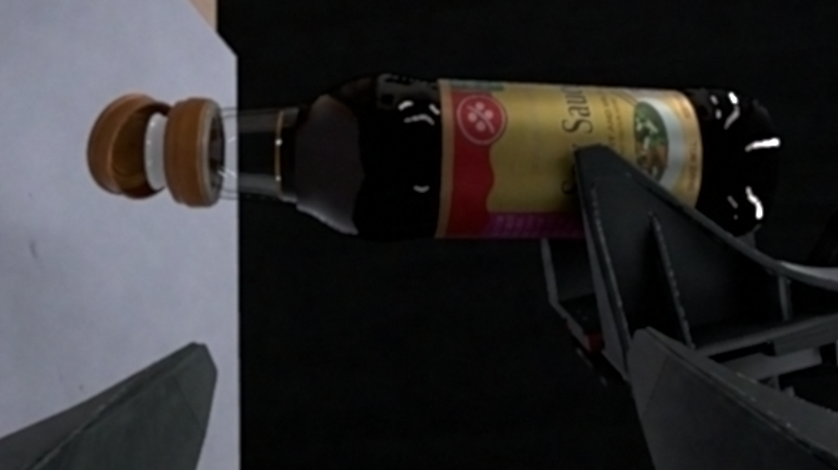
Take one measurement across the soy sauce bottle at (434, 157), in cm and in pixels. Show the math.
Actual span ≈ 25.1 cm
Edge pixels: (85, 157), (779, 157)
Apparent span = 779 - 85 = 694 px
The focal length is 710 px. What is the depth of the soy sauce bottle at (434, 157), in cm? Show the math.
Depth = focal length × actual span / apparent span = 710 × 25.1 / 694 = 25.7 cm
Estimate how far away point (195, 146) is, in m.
0.249
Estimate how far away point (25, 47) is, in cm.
34.8
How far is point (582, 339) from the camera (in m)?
0.306
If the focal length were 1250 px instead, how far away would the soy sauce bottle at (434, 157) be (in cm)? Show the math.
Depth = focal length × actual span / apparent span = 1250 × 25.1 / 694 = 45.2 cm
